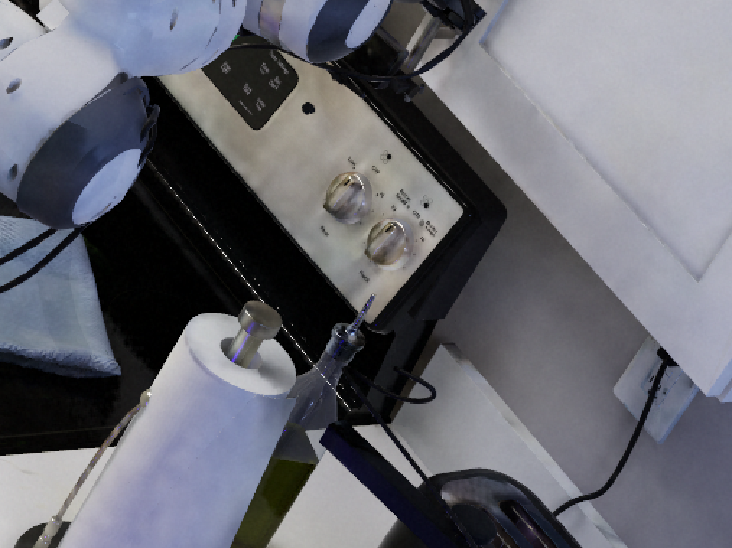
Input: I need to know which is nearer the camera, the surface at x=485, y=169 or the surface at x=698, y=302.
Output: the surface at x=698, y=302
Input: How far does the camera sit from the surface at x=534, y=429? In metres, please.
Output: ~3.42 meters
Input: The surface at x=731, y=12 nearer to the lens than the surface at x=80, y=268? Reply YES or NO.
Output: YES
Input: Give the depth of the surface at x=344, y=163 relative to the camera. In metres, please.
Output: ~3.43 meters
Input: distance the surface at x=698, y=302 and the surface at x=485, y=169
In metres, please.
Output: ~0.65 meters
